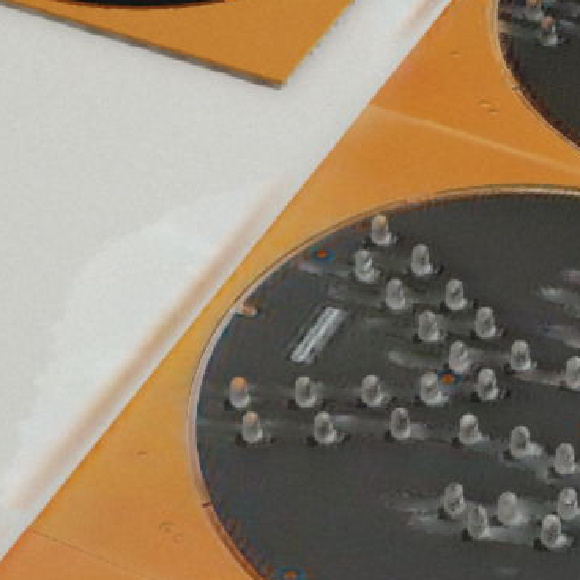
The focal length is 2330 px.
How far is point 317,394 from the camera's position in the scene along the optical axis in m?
0.665

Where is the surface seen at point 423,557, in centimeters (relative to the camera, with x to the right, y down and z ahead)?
(3.5, 7.1, 62.0)

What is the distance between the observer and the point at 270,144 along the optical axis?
75.2cm

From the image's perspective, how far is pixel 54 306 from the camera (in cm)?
70.1

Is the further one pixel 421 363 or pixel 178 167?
pixel 178 167

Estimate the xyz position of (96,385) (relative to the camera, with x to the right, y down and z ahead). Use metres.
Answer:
(-0.056, 0.028, 0.676)

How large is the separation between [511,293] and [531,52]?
0.380 feet

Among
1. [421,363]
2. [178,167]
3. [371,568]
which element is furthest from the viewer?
[178,167]

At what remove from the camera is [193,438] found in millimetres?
657

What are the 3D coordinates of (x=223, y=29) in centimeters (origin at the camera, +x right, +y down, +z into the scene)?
(-2.3, -8.8, 79.1)

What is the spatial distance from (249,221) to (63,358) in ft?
0.259

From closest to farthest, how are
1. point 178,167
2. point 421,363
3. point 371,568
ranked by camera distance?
point 371,568 < point 421,363 < point 178,167

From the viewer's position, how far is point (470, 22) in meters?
0.787

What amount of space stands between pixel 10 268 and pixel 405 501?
0.155 metres

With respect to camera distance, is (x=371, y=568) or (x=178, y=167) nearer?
(x=371, y=568)

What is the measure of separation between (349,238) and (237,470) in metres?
0.099

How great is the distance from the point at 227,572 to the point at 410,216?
14.9 centimetres

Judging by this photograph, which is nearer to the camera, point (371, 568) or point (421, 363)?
point (371, 568)

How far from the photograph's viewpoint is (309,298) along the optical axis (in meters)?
0.694

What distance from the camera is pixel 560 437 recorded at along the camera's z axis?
2.130 feet

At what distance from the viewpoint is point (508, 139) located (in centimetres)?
74.3

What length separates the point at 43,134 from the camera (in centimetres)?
76.0

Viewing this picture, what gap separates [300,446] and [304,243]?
3.34 inches
